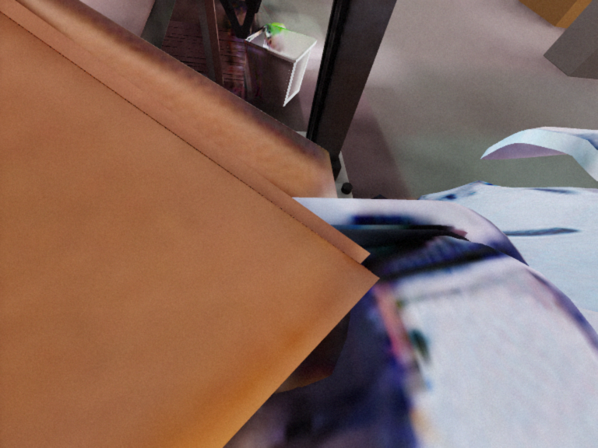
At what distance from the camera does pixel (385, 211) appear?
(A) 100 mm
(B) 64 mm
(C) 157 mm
A
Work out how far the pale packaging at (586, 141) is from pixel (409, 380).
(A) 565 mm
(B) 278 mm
B
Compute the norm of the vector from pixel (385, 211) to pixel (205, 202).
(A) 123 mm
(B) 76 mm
B
